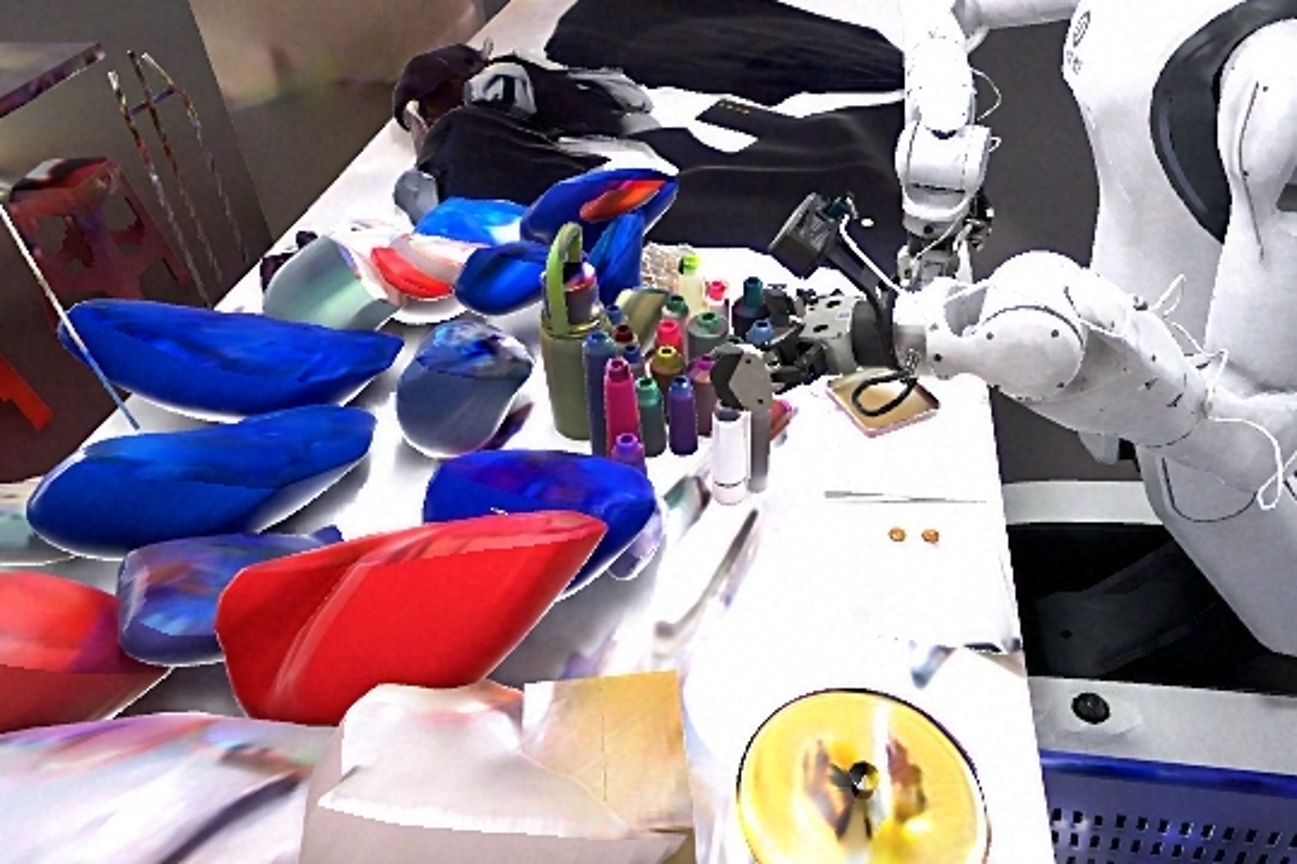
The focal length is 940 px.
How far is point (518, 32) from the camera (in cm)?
254.9
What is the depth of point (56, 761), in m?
0.77
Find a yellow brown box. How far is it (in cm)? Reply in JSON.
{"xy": [571, 735], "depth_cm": 75.9}
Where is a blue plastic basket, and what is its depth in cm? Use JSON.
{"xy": [1108, 788], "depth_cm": 117.7}
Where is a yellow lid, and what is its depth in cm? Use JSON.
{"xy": [867, 805], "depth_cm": 72.3}
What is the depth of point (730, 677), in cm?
93.8
